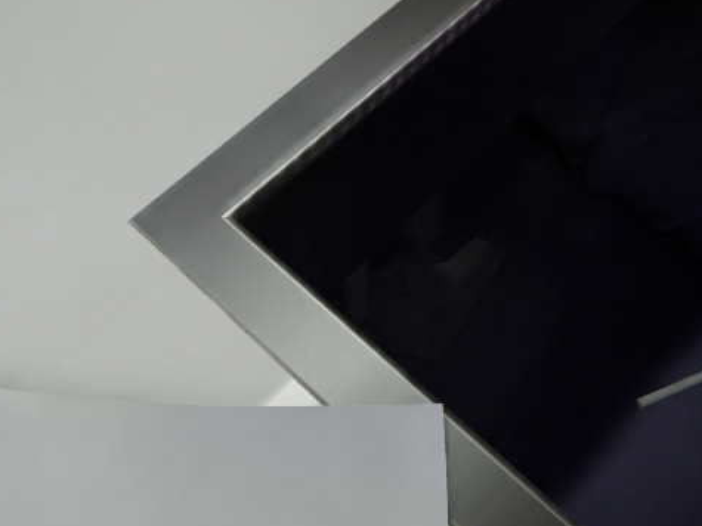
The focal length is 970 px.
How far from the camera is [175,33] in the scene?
0.873 feet

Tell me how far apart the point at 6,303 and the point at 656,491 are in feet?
1.46

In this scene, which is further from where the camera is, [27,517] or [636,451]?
[636,451]

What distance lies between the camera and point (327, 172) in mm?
262

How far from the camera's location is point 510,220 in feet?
2.17

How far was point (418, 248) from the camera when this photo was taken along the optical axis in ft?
2.15

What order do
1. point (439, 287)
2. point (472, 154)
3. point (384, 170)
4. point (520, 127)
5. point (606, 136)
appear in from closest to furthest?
point (384, 170) < point (472, 154) < point (439, 287) < point (606, 136) < point (520, 127)

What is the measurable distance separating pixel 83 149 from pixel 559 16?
0.527 feet

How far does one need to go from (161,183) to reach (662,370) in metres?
0.43

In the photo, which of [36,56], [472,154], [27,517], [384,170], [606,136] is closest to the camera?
[27,517]

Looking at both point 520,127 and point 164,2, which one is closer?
point 164,2

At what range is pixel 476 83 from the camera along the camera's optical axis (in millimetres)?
300

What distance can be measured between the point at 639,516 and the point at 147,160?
0.42 metres

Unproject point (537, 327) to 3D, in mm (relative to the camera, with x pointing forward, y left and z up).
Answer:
(617, -119, -41)

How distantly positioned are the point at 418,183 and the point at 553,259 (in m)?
0.35

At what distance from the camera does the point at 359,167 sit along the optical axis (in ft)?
0.90

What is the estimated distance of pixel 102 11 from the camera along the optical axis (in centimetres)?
27.0

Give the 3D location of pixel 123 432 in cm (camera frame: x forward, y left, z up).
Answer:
(21.0, 4.9, -3.6)

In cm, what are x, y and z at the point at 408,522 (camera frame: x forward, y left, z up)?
(20.0, -1.2, -5.4)

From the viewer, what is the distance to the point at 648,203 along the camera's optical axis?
2.134ft

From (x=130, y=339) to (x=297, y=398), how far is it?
0.135ft

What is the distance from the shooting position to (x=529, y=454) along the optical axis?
58.6 cm

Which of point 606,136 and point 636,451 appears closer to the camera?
point 636,451
